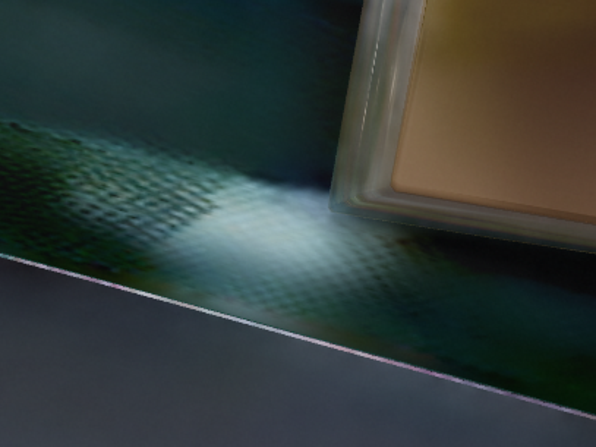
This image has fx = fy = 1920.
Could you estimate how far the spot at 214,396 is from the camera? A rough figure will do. ~61 inches
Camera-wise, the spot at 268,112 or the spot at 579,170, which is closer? The spot at 579,170
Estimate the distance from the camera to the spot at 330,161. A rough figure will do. ~30 inches
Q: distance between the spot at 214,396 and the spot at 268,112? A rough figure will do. ~32 inches
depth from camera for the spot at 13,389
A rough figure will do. ~61 inches
